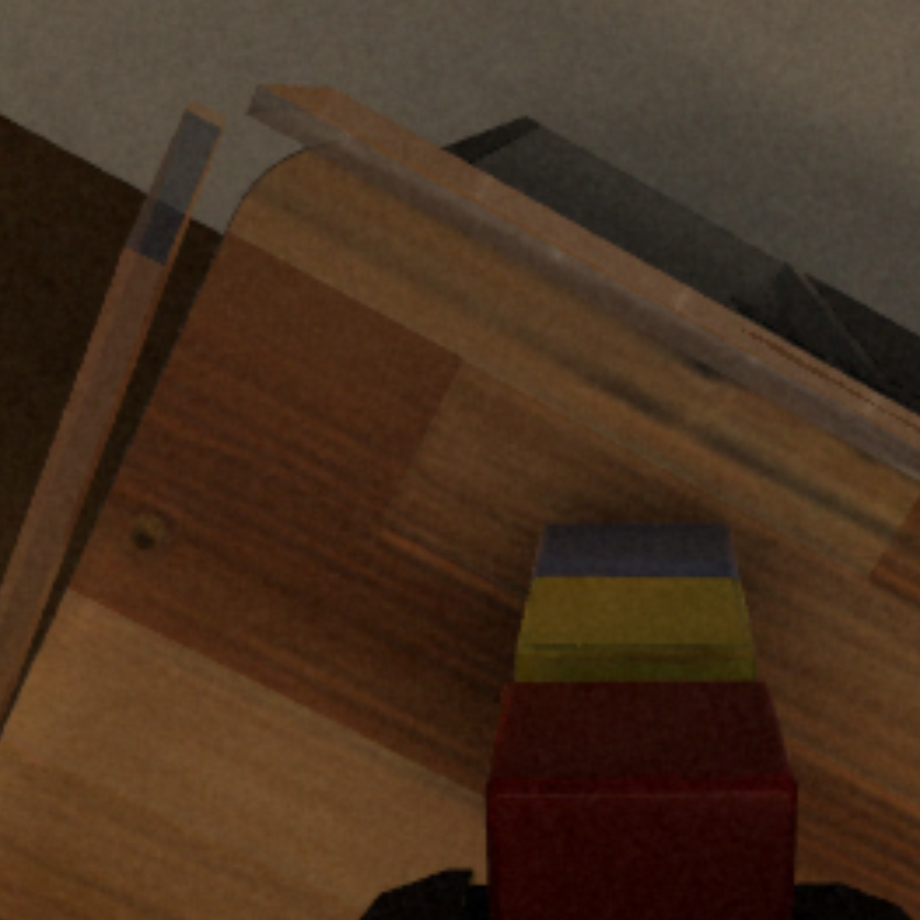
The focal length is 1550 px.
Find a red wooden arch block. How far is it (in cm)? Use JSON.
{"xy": [620, 855], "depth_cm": 14.8}
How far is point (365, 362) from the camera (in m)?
0.227
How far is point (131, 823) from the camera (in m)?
0.252
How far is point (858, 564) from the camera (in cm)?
23.6
